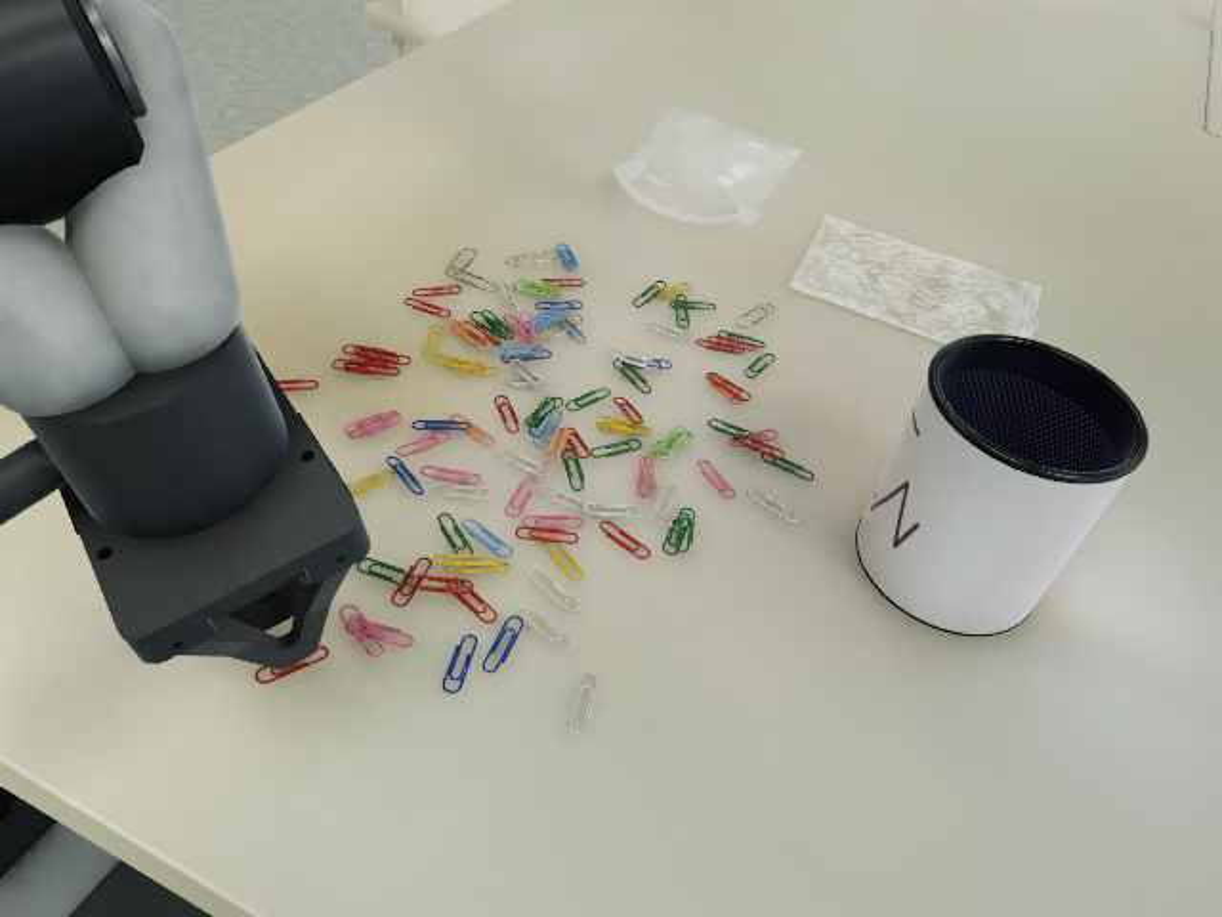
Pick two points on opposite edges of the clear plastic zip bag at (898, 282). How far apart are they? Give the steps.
True size: about 14.5 cm
Endpoints: (805, 252), (1036, 328)
Apparent size = sqrt((1036 - 805)^2 + (328 - 252)^2) = 243 px
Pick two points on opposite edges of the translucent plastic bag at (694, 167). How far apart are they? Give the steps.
True size: about 9.1 cm
Endpoints: (641, 147), (767, 195)
Apparent size = sqrt((767 - 641)^2 + (195 - 147)^2) = 135 px
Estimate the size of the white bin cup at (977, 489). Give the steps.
True size: about 12.7 cm
Endpoints: (893, 604), (1076, 356)
Apparent size = sqrt((1076 - 893)^2 + (604 - 356)^2) = 308 px
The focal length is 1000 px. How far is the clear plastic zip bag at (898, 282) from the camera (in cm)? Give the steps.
Depth = focal length * true size / apparent size = 1000 * 14.5 / 243 = 59.7 cm
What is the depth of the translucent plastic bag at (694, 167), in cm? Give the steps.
Depth = focal length * true size / apparent size = 1000 * 9.1 / 135 = 67.4 cm
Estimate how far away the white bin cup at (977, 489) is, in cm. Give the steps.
Depth = focal length * true size / apparent size = 1000 * 12.7 / 308 = 41.2 cm
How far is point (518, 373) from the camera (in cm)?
50.3
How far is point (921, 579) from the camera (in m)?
0.415
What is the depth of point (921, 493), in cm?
39.8
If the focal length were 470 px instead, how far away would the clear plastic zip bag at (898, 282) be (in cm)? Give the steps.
Depth = focal length * true size / apparent size = 470 * 14.5 / 243 = 28.0 cm
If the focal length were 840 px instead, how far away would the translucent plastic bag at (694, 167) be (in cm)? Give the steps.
Depth = focal length * true size / apparent size = 840 * 9.1 / 135 = 56.6 cm
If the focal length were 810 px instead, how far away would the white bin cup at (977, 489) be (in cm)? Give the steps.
Depth = focal length * true size / apparent size = 810 * 12.7 / 308 = 33.4 cm
